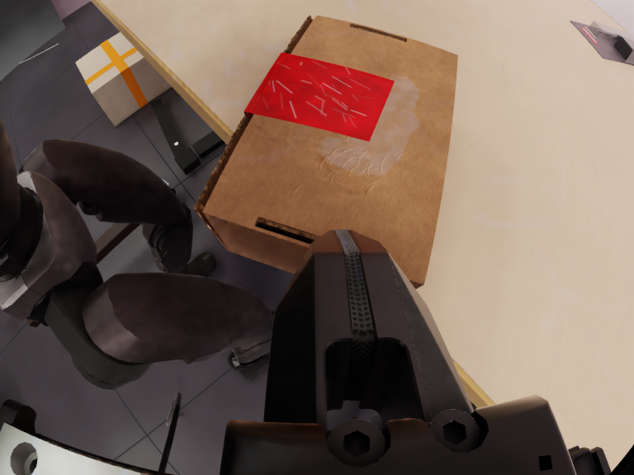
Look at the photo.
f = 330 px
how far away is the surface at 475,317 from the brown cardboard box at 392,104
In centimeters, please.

Roughly 13.0 cm.

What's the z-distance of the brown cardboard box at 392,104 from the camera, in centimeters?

Roughly 15.3 cm.

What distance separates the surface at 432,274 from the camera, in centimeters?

Roughly 18.4 cm.

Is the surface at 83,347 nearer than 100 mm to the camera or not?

Nope.

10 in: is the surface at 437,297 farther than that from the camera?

Nope.

